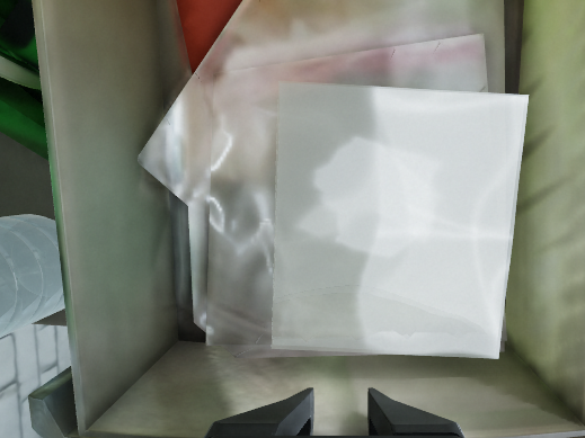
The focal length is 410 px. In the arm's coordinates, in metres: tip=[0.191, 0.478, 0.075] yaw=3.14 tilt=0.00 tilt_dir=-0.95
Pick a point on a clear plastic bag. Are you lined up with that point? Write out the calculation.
Clear plastic bag: pixel (379, 214)
Spot straight below the gripper: (343, 338)
Gap right in the image ≈ 0.019 m
Gap up in the image ≈ 0.082 m
Image right, in the arm's axes = (cos(yaw), sin(yaw)) = (cos(3.14), sin(3.14)) = (-1.000, 0.002)
Image up, in the arm's axes = (-sin(yaw), cos(yaw)) = (-0.002, -1.000)
Move = gap right · image right + gap up · image up = 0.019 · (-1.000, 0.002) + 0.082 · (-0.002, -1.000) = (-0.019, -0.082) m
Goal = tip + move = (0.191, 0.478) + (-0.019, -0.082) = (0.172, 0.396) m
Length of the move = √((-0.019)² + (-0.082)²) = 0.084 m
Lined up (within 0.02 m)? 0.084 ≥ 0.02, so no
